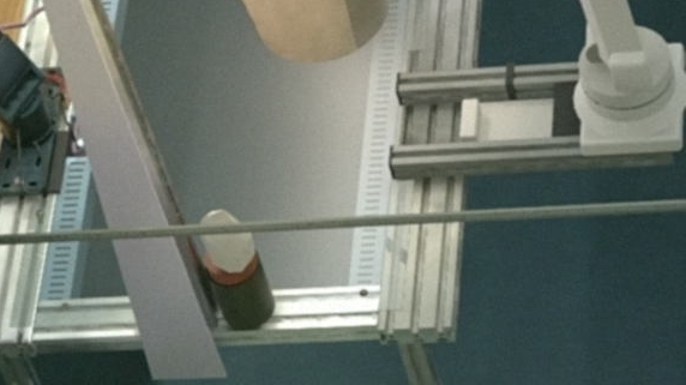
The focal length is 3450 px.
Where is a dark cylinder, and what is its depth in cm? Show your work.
Position in the image: (240, 301)
Edge pixels: (212, 287), (263, 268)
Size in the image = sqrt((263 - 212)**2 + (287 - 268)**2) = 54 px
Actual size ~ 6.4 cm
Depth = focal length * actual size / size in the image = 3450 * 6.4 / 54 = 408.9 cm
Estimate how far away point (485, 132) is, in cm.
423.3
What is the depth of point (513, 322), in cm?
498.7
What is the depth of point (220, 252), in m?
4.01
